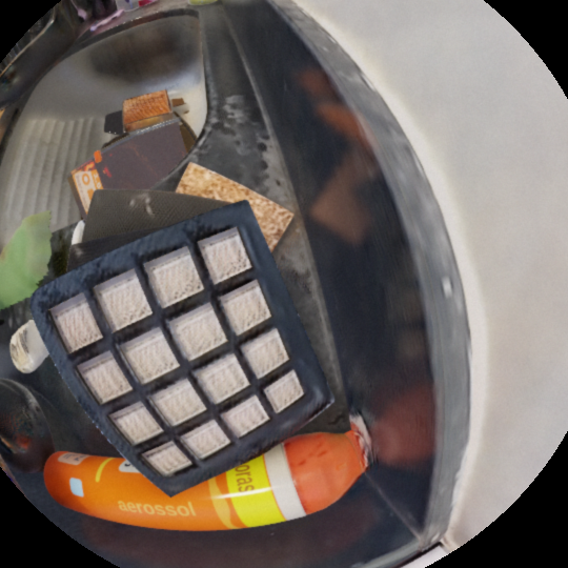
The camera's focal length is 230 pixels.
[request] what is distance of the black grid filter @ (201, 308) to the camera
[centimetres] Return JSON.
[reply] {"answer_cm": 9.9}
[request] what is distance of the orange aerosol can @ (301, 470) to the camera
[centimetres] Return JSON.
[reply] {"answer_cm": 9.9}
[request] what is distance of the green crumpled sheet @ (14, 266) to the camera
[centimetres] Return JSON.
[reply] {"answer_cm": 10.0}
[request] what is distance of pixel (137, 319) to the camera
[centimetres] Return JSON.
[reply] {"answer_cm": 8.5}
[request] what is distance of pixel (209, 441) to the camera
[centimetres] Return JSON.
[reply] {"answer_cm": 9.9}
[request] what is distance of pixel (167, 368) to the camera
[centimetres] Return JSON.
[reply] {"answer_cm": 9.1}
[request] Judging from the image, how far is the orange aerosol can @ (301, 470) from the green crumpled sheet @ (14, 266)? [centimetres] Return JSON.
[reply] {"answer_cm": 26.1}
